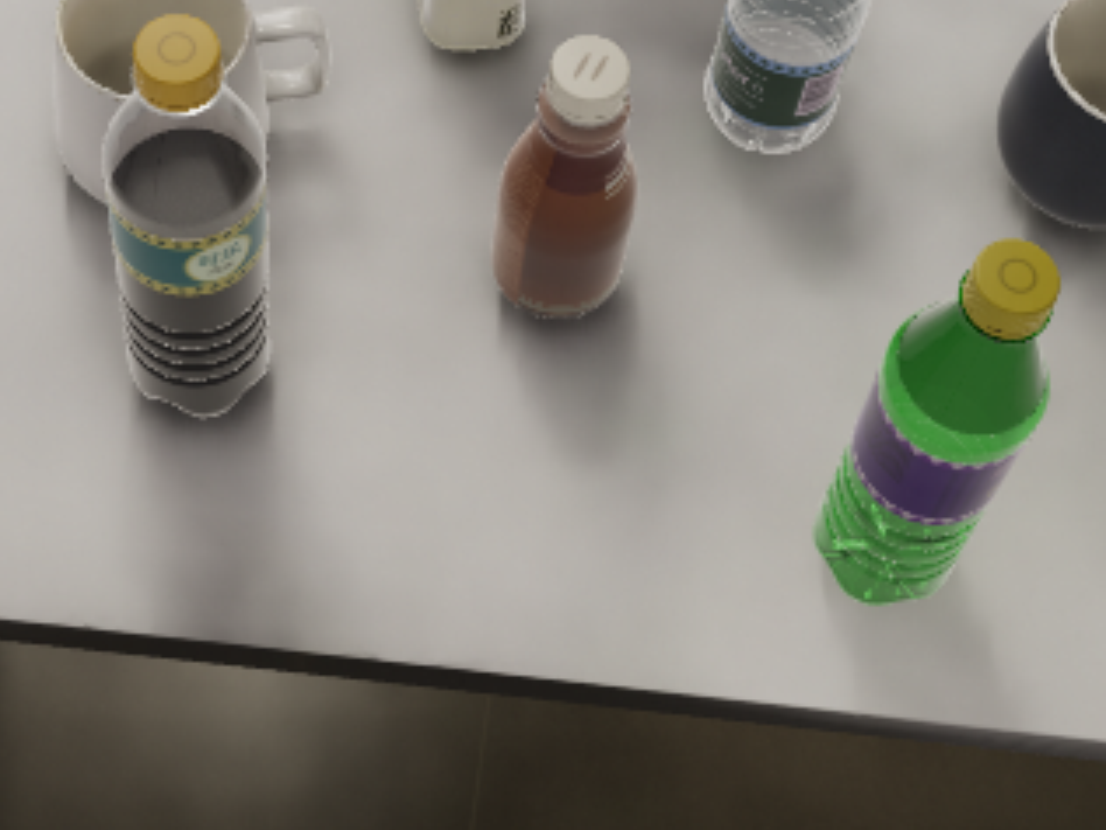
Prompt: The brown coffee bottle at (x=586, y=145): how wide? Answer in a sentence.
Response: That'd be about 5.4 cm.

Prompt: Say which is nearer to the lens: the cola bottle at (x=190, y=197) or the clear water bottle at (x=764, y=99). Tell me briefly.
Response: Going with the cola bottle.

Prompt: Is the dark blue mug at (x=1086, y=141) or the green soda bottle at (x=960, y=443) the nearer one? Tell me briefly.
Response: The green soda bottle, by the look of it.

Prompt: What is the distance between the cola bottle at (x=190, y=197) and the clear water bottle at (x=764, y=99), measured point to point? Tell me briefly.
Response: About 30.5 cm.

